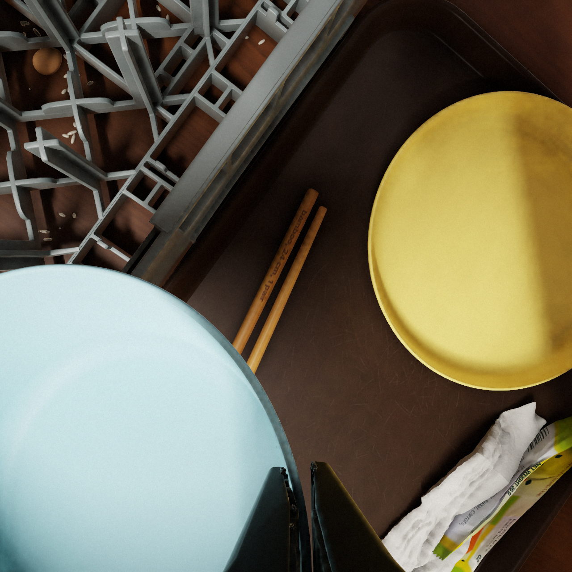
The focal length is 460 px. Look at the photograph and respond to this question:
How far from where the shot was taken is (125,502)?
13.6 centimetres

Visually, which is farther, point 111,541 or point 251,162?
point 251,162

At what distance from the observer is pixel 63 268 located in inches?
4.10

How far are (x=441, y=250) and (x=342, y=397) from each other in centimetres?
11.5

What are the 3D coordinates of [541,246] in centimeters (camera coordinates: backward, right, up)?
(-31.3, 17.3, 2.6)

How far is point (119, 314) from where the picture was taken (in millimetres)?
128

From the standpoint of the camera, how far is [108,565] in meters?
0.13

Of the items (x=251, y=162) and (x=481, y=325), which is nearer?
(x=251, y=162)

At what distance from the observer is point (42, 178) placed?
243 mm

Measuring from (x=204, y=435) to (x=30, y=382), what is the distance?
0.191 ft

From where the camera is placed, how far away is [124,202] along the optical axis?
0.895 ft

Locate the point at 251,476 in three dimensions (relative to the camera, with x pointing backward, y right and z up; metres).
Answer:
(-0.130, -0.010, -0.054)

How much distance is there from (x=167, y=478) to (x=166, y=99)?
0.20 meters

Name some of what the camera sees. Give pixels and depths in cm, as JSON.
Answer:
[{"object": "grey dish rack", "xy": [218, 166], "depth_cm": 18.4}, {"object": "yellow green snack wrapper", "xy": [488, 516], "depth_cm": 29.2}]

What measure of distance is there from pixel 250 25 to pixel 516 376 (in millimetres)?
275

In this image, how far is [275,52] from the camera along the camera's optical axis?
0.18m

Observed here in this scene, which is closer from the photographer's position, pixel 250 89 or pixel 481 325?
pixel 250 89

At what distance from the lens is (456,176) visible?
0.30 meters
